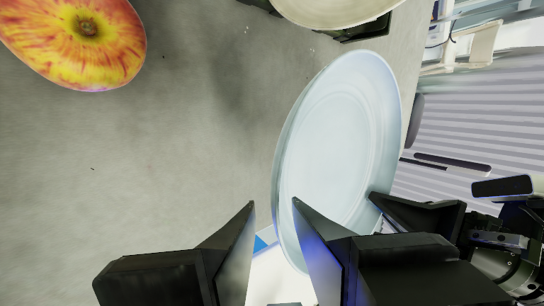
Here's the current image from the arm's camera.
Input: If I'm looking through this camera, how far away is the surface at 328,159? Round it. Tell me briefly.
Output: Estimated at 18cm.
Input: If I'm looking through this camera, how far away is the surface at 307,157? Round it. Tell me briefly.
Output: Estimated at 16cm.
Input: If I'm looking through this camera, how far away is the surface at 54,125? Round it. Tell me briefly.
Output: Estimated at 15cm.
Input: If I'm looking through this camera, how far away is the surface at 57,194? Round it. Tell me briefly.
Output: Estimated at 16cm.
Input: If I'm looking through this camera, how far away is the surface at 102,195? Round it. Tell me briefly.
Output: Estimated at 18cm.
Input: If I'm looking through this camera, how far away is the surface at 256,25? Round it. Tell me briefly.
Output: Estimated at 24cm.
